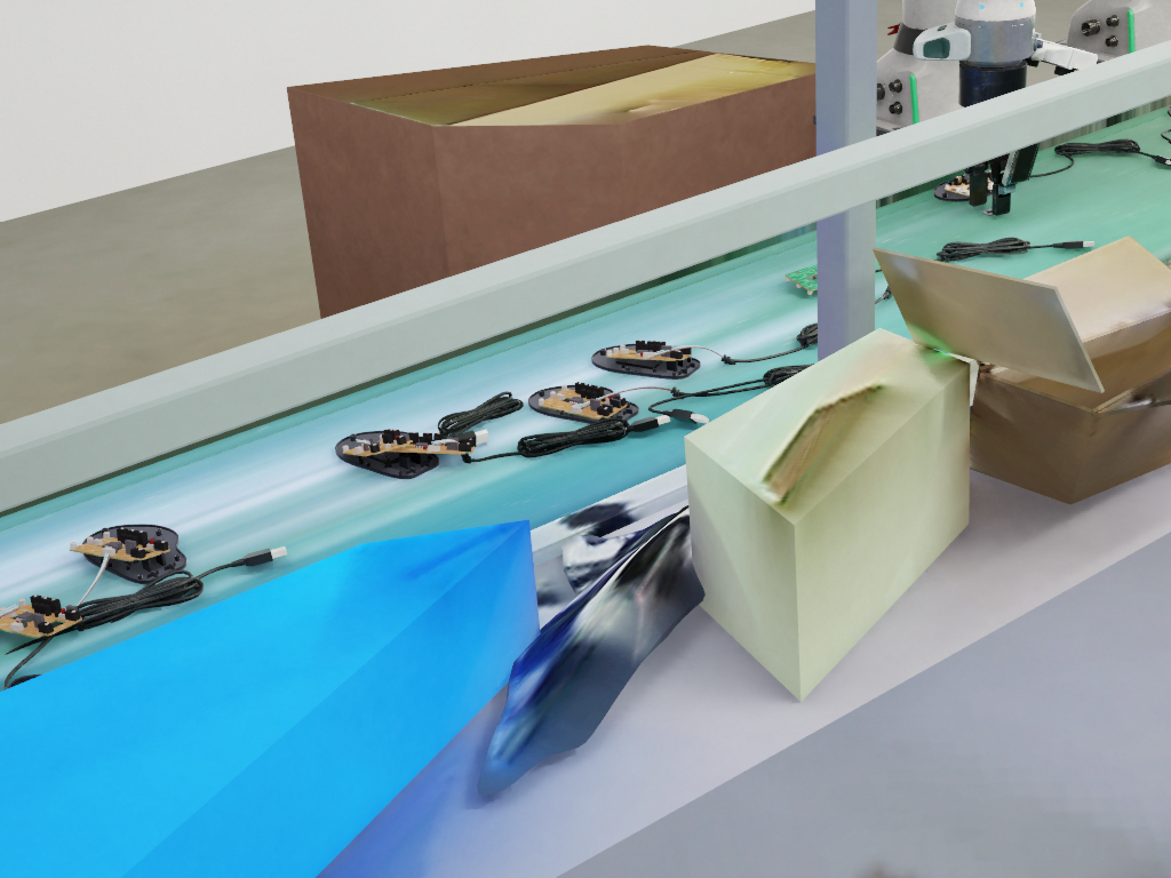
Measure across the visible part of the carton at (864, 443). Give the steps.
True span: about 32.6 cm
Opposite edges: (703, 609), (1024, 280)
Apparent span = sqrt((1024 - 703)^2 + (609 - 280)^2) = 460 px
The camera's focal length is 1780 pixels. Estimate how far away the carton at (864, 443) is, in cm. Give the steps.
Depth = focal length * true span / apparent span = 1780 * 32.6 / 460 = 126.1 cm
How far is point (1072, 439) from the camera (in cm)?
132.4
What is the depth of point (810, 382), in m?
1.34
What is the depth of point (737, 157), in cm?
247.2
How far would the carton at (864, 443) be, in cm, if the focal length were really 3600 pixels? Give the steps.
Depth = focal length * true span / apparent span = 3600 * 32.6 / 460 = 255.1 cm
